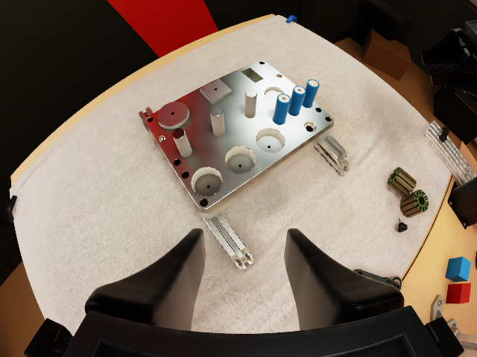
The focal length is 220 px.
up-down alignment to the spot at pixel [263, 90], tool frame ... up: 10 cm
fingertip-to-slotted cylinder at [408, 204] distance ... 34 cm
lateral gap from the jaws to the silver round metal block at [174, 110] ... left: 10 cm
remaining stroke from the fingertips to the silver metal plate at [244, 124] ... 21 cm
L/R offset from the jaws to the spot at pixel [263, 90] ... right: 3 cm
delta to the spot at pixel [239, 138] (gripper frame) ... left: 1 cm, up: 3 cm, forward: 20 cm
